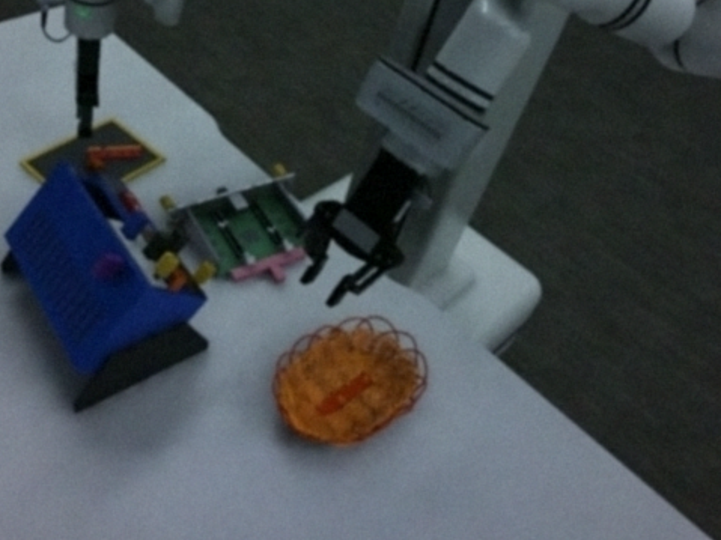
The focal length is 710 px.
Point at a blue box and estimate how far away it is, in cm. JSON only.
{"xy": [110, 316], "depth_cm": 65.4}
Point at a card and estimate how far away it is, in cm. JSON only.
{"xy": [256, 215], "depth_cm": 90.9}
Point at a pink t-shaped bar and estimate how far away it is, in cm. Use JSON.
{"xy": [259, 268], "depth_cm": 84.9}
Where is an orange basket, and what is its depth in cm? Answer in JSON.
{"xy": [331, 435], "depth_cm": 70.9}
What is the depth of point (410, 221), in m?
1.26
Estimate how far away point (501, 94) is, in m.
1.05
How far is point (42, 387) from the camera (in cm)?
71.2
